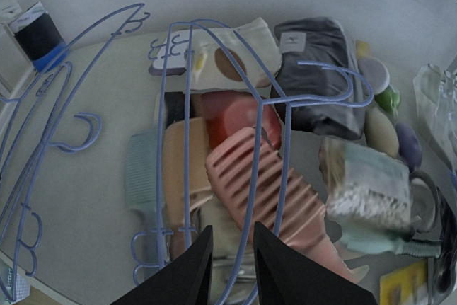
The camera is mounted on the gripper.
### Lateral offset, tool tip to the blue hanger at 286,99? Report lengths in millimeters. Format: JSON Count left as positive.
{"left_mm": -59}

### Given the gripper's current pointing direction, how far ahead of the fingertips is the translucent whitish packaging at 434,95? Report lengths in millimeters. Format: JSON
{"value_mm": 163}

### Distance, please: fingertips to the spot at pixel 373,181. Report lengths in millimeters. Format: JSON
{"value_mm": 164}

